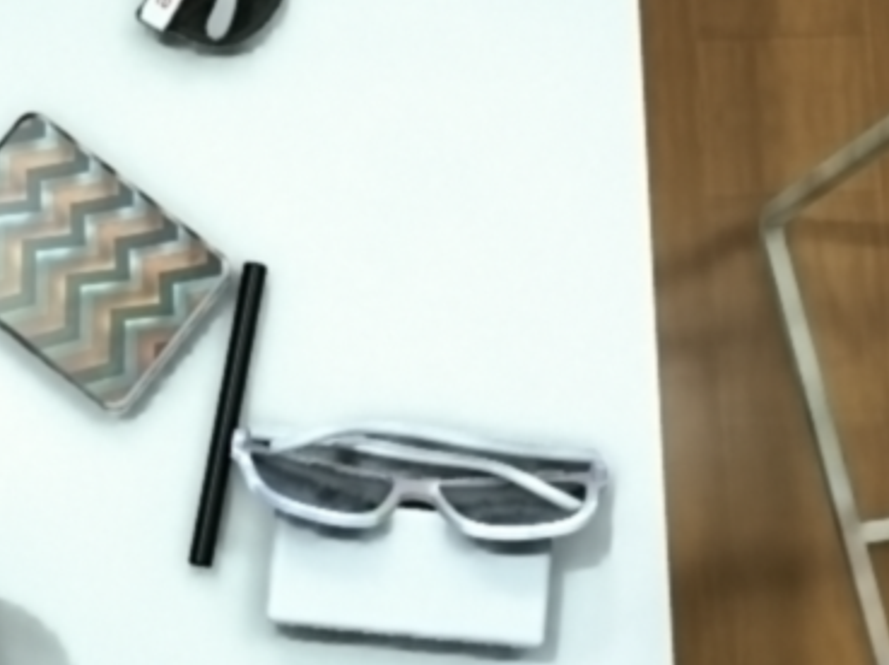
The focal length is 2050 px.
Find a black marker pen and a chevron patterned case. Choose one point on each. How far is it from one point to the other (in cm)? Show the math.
Black marker pen: pixel (242, 340), depth ≈ 82.4 cm
Chevron patterned case: pixel (114, 275), depth ≈ 81.9 cm
Gap in the image plane ≈ 5.7 cm
Depth gap = 82.4 - 81.9 = 0.5 cm
Distance = sqrt(gap in the image plane^2 + depth gap^2) = sqrt(5.7^2 + 0.5^2) = 5.7 cm
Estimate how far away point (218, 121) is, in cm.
84.3
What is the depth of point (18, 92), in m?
0.842
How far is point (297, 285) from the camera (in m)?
0.837
